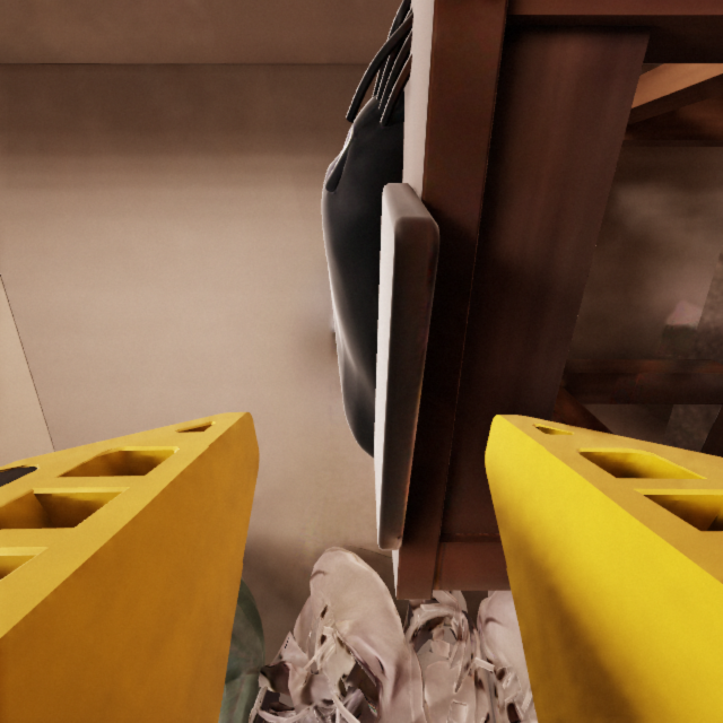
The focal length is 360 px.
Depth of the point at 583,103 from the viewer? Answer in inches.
It's roughly 4.9 in from the lens.

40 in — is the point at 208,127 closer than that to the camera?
yes

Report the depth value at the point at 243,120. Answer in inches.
Looks like 15.6 in.

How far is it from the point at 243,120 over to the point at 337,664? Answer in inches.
Roughly 24.9 in in a straight line.

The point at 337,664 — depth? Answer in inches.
The point at 337,664 sits about 16.4 in away.

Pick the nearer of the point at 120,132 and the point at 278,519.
The point at 120,132 is closer to the camera.

